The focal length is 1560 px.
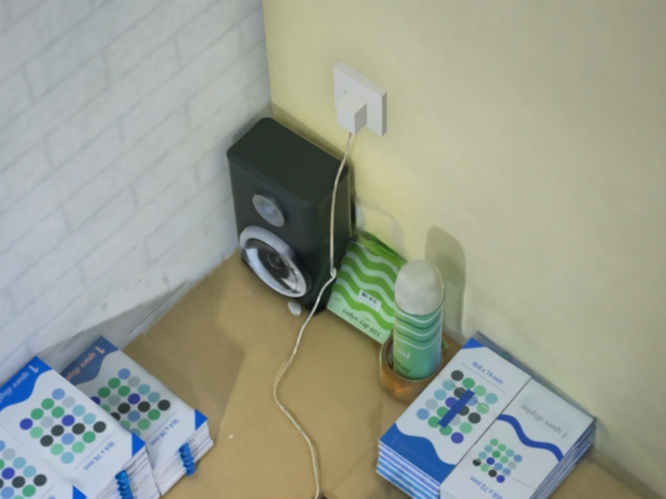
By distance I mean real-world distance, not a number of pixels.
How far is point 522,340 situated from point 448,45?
0.503 meters

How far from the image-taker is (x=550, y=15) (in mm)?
1635

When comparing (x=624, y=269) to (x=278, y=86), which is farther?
(x=278, y=86)

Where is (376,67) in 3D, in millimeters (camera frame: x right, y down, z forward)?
(55, -228, 1959)

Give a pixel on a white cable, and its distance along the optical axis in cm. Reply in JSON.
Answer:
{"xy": [333, 272], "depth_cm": 215.7}

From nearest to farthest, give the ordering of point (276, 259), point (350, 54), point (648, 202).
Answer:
point (648, 202) → point (350, 54) → point (276, 259)

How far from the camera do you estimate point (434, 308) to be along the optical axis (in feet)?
6.792

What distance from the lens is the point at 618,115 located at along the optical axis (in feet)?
5.447

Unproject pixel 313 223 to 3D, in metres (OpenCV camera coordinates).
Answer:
(-0.026, -0.035, 2.151)

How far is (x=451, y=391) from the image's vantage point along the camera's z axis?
2.151 m

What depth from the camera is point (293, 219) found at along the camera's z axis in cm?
216.2

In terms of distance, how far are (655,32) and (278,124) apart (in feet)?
2.537

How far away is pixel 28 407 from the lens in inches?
81.30

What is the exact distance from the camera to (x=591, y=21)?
62.70 inches

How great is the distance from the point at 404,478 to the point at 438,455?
0.214ft

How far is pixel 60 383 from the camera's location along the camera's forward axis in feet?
6.839

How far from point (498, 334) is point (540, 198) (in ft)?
1.154

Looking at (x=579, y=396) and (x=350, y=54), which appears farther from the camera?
(x=579, y=396)
